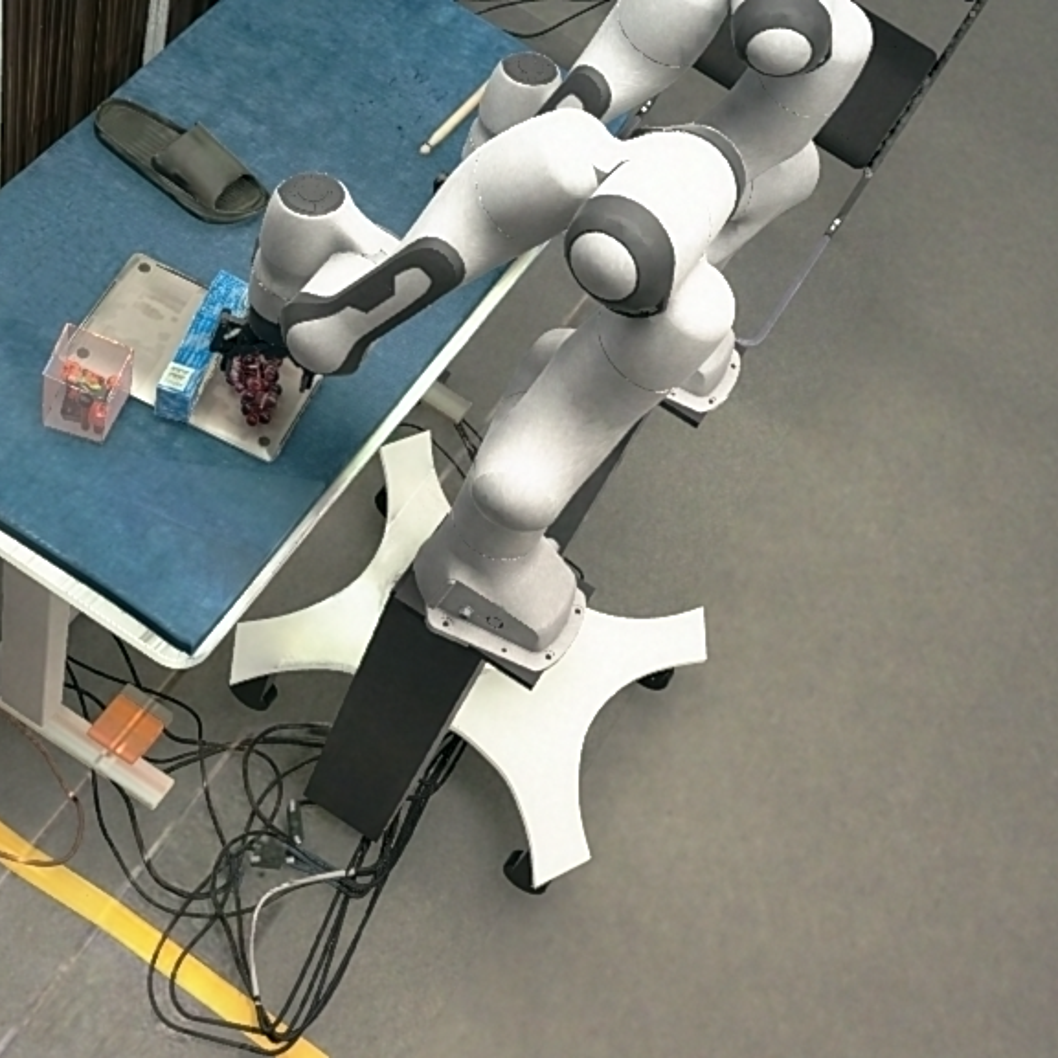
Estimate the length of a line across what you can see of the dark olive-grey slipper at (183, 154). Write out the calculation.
Physical size ≈ 10.8 cm
Opposite edges: (156, 189), (205, 127)
Size in the image = √((205 − 156)² + (189 − 127)²) = 79 px
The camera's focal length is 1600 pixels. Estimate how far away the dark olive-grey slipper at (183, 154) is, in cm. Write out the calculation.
Distance from the camera = focal length × physical size ÷ size in the image = 1600 × 10.8 ÷ 79 = 218.7 cm
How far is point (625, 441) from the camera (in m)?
2.350
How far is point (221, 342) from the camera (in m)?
1.884
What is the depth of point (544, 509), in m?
1.647
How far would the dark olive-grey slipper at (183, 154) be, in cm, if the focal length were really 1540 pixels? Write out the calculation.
Distance from the camera = focal length × physical size ÷ size in the image = 1540 × 10.8 ÷ 79 = 210.5 cm
